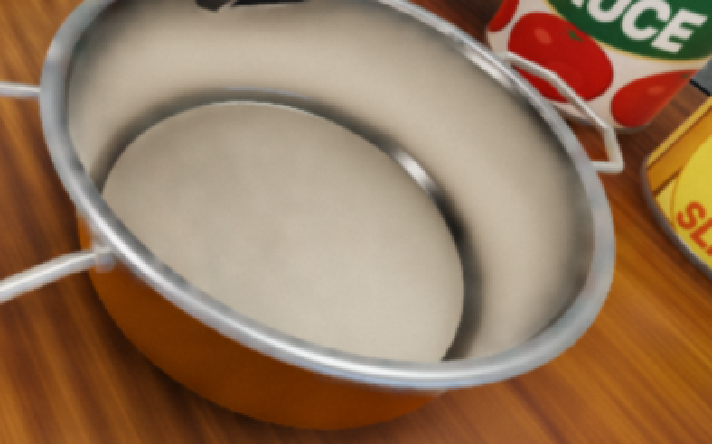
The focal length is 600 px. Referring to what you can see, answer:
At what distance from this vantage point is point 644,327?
15.2cm

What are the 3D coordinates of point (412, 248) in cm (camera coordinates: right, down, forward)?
(1.2, 0.6, 13.6)

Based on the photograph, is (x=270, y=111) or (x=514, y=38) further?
(x=514, y=38)

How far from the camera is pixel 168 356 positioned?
8.9 cm

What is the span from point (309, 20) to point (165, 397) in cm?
8.9

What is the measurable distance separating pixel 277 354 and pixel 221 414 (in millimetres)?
36

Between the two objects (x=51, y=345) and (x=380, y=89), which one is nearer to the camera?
(x=51, y=345)

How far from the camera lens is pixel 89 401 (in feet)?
0.299

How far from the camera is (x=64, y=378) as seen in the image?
9.1 cm

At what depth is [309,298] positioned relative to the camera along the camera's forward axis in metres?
0.117

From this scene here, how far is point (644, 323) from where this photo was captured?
15.3 cm

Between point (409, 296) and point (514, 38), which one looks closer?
point (409, 296)

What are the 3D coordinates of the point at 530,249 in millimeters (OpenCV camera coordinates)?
(33, 5, 123)

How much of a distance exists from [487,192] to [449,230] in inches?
0.50

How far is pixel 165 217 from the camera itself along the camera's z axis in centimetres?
11.5

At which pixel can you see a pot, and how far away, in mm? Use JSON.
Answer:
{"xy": [384, 228], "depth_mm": 137}

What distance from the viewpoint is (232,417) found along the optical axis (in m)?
0.099

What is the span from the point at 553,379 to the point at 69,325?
95mm
